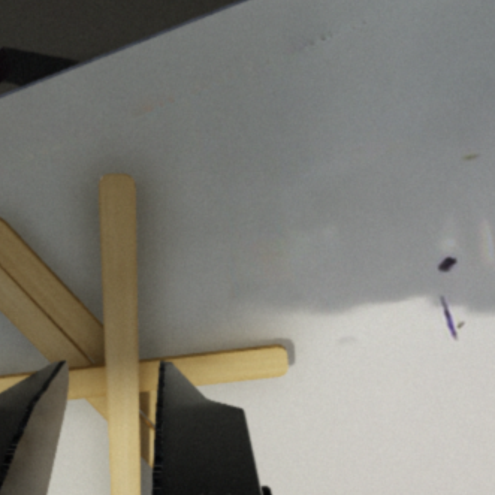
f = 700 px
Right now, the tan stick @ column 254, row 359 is 2 inches from the gripper tips.
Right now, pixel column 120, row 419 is 2 inches from the gripper tips.
